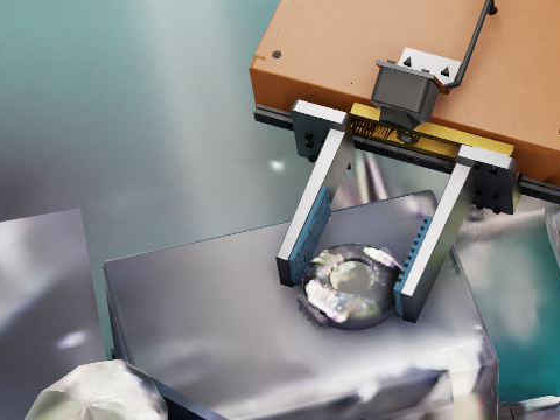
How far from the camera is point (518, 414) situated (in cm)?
125.2

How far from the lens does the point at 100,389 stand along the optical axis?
1.12m

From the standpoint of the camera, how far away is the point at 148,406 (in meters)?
1.12

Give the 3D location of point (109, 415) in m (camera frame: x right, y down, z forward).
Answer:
(-0.069, 0.083, 1.113)

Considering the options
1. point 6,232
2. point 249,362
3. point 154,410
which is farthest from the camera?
point 6,232

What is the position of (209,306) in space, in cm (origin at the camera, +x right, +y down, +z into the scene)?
(-3.1, 4.3, 122.8)

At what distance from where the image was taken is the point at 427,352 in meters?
1.21

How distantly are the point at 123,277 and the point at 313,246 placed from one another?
86mm

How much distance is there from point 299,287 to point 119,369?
0.415ft

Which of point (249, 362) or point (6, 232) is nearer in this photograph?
point (249, 362)

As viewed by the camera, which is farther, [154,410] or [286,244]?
[286,244]

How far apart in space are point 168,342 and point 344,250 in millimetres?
88

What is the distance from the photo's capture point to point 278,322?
1220mm

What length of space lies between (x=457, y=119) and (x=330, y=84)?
6.1cm

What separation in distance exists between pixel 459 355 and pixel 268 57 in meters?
0.17

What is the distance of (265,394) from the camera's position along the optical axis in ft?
3.92

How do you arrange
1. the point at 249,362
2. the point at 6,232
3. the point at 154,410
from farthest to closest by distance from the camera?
the point at 6,232 > the point at 249,362 > the point at 154,410

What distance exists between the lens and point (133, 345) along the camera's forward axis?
3.986 ft

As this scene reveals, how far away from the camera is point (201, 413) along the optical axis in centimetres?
112.7

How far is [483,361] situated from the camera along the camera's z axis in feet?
3.94

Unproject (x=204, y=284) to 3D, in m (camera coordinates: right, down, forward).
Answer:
(-0.034, 0.033, 1.236)

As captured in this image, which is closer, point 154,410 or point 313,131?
point 154,410

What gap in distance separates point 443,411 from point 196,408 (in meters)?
0.13
